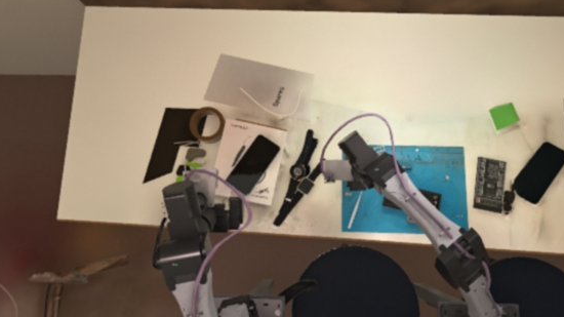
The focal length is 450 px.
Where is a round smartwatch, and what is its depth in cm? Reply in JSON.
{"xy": [296, 167], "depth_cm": 127.5}
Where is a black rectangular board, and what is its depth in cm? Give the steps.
Location: (489, 189)
Edges: (487, 211), (492, 159)
Size in pixels = sqrt((492 - 487)**2 + (211 - 159)**2) = 52 px
Physical size ~ 14.7 cm
Depth = focal length * physical size / size in pixels = 450 * 14.7 / 52 = 127.2 cm
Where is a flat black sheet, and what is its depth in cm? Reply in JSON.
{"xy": [165, 155], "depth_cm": 132.5}
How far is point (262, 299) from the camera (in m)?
1.220
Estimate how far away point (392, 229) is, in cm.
125.2
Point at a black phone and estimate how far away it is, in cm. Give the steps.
Location: (532, 173)
Edges: (521, 197), (556, 146)
Size in pixels = sqrt((556 - 521)**2 + (197 - 146)**2) = 62 px
Physical size ~ 17.9 cm
Depth = focal length * physical size / size in pixels = 450 * 17.9 / 62 = 129.9 cm
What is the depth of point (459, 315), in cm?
119.0
